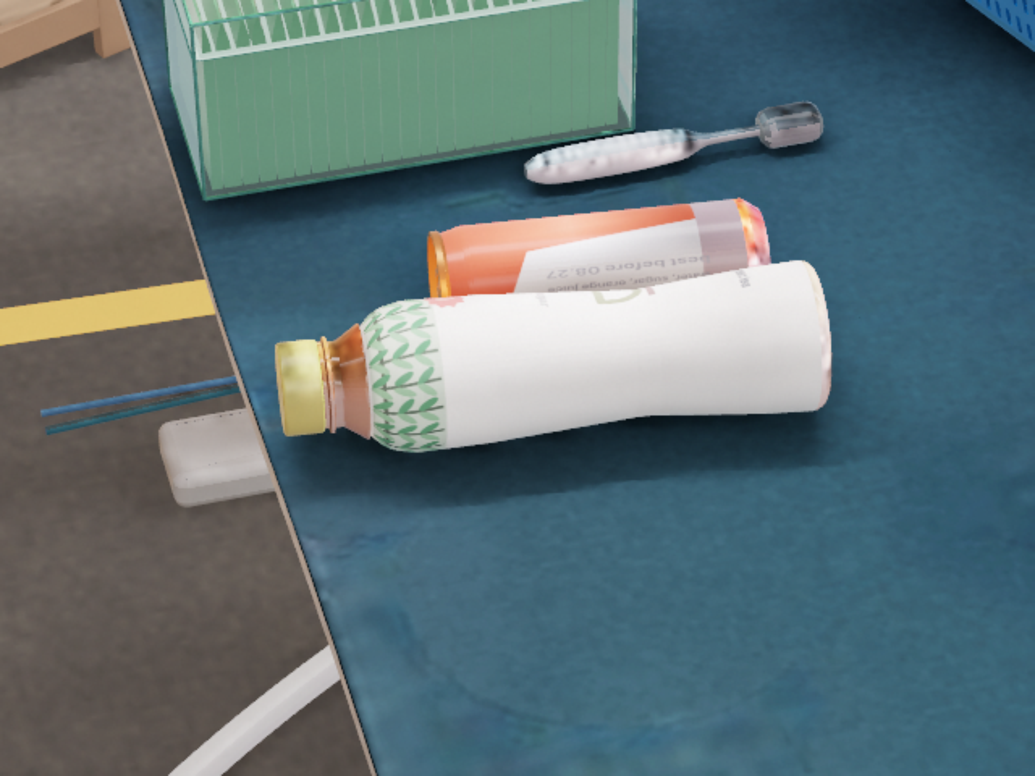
What's the minimum gripper opening that fits around the white bottle @ <573, 382> in meters? 0.06 metres
How long do you think the white bottle @ <573, 382> is in meters? 0.21 metres
How far do you reckon the brush @ <770, 125> is from the white bottle @ <573, 382> in meters? 0.24 metres
